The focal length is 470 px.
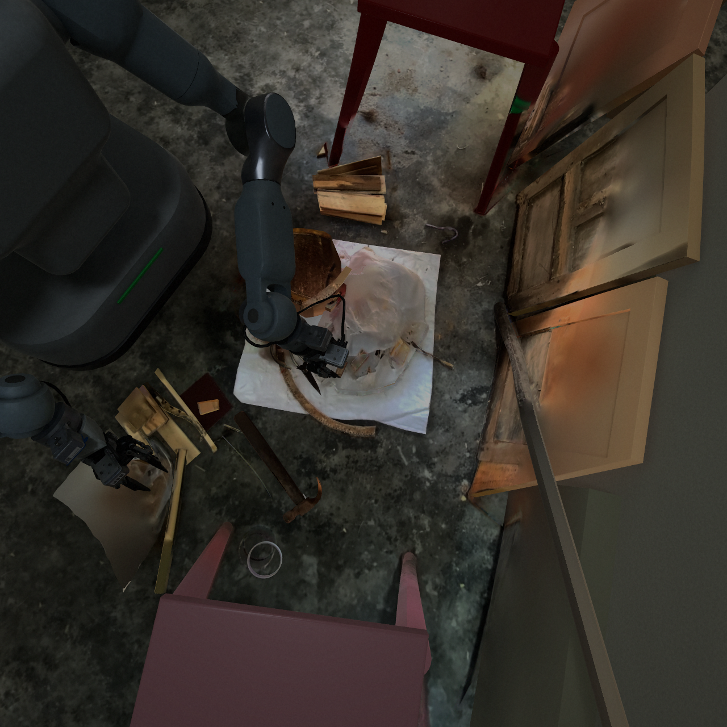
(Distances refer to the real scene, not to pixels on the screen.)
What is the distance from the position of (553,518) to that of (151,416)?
950 mm

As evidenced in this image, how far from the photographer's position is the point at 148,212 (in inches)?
41.41

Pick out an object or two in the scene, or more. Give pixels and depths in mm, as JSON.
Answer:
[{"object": "wooden door", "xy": [615, 203], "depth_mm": 996}, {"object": "white sheet", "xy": [401, 398], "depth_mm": 1264}, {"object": "long dark bar", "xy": [541, 468], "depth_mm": 899}, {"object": "wood offcut", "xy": [133, 404], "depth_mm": 1193}, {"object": "long narrow wooden strip", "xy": [175, 513], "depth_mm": 1154}]

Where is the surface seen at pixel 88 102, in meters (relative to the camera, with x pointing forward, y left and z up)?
(0.652, 0.380, 0.360)

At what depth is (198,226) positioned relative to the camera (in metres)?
1.184

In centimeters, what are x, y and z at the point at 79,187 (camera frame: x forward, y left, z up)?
(73.8, 44.5, 27.5)

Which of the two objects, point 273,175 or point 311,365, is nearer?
point 273,175

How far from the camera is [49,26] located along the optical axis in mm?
564

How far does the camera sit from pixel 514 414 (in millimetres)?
1145

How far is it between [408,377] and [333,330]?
241 mm

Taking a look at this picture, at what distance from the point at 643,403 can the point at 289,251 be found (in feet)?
2.253

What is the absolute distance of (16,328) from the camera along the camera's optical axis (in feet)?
3.255

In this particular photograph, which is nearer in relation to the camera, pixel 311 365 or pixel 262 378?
pixel 311 365

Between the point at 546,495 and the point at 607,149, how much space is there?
77.6 cm

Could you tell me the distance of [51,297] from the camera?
3.282 feet

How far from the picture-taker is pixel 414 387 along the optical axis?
50.07 inches

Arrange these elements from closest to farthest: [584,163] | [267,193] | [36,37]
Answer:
1. [36,37]
2. [267,193]
3. [584,163]

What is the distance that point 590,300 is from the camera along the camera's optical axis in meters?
1.002
